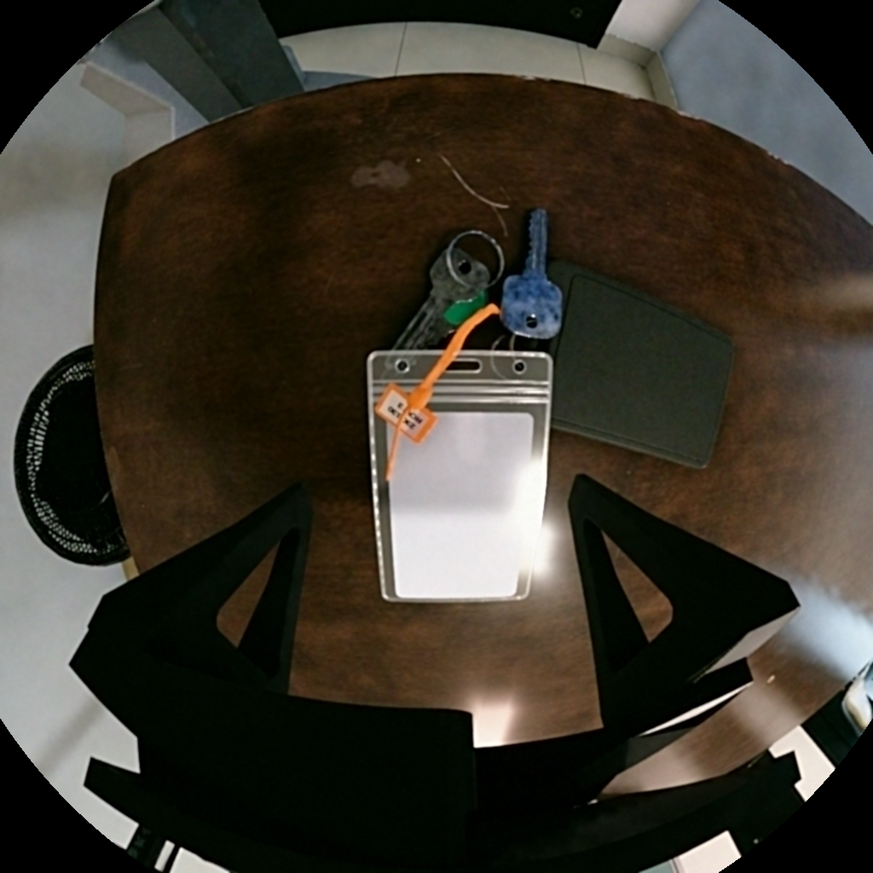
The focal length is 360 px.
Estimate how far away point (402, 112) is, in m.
0.112
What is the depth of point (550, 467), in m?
0.141
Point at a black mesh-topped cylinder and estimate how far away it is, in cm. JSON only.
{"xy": [67, 431], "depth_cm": 27.7}
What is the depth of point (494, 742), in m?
0.176
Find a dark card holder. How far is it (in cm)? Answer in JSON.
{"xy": [662, 408], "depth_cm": 13.0}
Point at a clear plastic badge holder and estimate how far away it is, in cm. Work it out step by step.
Position in the image: (453, 497)
Edge pixels: (369, 416), (550, 416)
Apparent span = 550 - 369 = 181 px
Actual span ≈ 6.7 cm
Depth = focal length · actual span / apparent span = 360 · 6.7 / 181 = 13.3 cm
